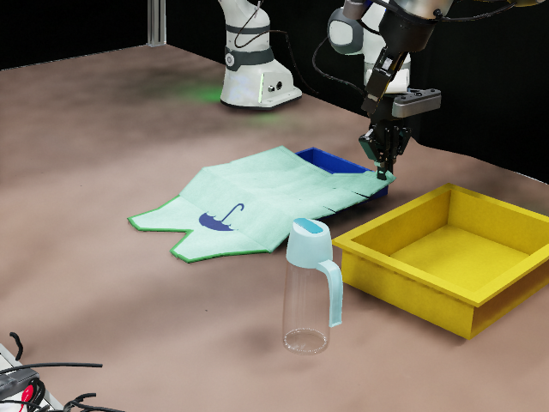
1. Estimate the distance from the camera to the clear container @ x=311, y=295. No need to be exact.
~1.3 m
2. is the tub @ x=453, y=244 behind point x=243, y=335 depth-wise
yes
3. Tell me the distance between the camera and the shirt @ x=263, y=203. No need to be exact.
~1.7 m
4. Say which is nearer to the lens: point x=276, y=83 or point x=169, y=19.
point x=276, y=83
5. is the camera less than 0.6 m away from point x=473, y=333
no
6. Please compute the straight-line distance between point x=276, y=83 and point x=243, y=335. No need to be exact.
~1.1 m
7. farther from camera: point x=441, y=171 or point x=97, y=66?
point x=97, y=66
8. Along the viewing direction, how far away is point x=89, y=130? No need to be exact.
~2.2 m
